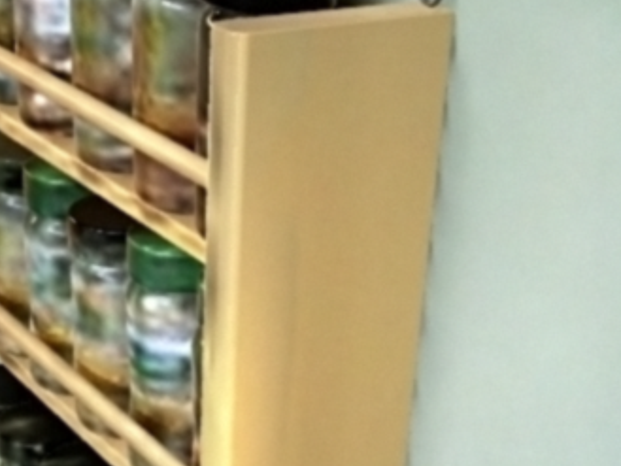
Query: What's the camera depth reading for the point at [569, 338], in metres?
Result: About 0.386 m from the camera.
Query: Distance of the point at [480, 444] relative to the point at [484, 10], in metres?
Result: Around 0.158 m, point to point.
Query: What's the range from the camera to the point at [212, 395], in metres?
Result: The point at [212, 395] sits about 0.398 m away.
